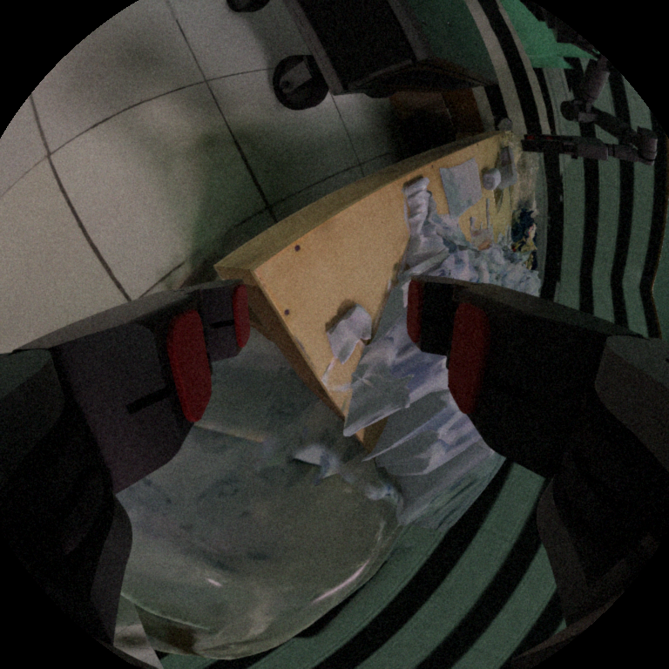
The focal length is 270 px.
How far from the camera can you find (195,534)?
0.29 m

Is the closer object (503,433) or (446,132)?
(503,433)

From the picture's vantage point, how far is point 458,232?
0.41m

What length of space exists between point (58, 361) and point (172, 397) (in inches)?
1.34

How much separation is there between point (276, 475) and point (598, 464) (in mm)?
404

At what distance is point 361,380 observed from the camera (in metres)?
0.31

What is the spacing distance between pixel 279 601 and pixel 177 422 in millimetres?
412

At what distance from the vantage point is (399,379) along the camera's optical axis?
0.29 meters

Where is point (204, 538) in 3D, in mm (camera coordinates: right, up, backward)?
(-203, -318, -295)

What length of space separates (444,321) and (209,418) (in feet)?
1.13

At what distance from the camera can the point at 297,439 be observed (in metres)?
0.38

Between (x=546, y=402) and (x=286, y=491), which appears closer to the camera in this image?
(x=546, y=402)

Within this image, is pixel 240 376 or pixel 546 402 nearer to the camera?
pixel 546 402

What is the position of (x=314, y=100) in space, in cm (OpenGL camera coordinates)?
(-4.2, 48.5, -40.4)

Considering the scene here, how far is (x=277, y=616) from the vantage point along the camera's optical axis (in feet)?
0.77

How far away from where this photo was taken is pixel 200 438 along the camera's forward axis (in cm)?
32.7

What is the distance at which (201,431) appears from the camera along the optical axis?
1.086 feet
